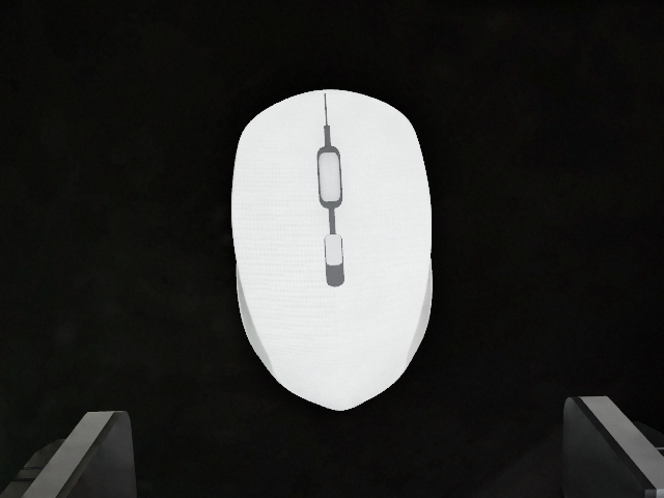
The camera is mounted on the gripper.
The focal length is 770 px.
For this image, is the spot at pixel (347, 435) less than 0.1 m away from the camera? Return a boolean.
false
From the camera's point of view, which is nearer: the white wireless mouse @ (320, 285) or the spot at pixel (89, 472)? Tell me briefly.
Looks like the spot at pixel (89, 472).
Seen from the camera, which is farther off, the spot at pixel (10, 338) or the spot at pixel (26, 485)? Tell me briefly.
The farther one is the spot at pixel (10, 338).
Estimate depth: the spot at pixel (350, 74). A rough figure will do. Tell me briefly.
Close to 0.24 m.
Determine the distance from the spot at pixel (10, 338) to the white wireless mouse @ (320, 285). A rough figure will do. Tell me briefly.
~0.11 m
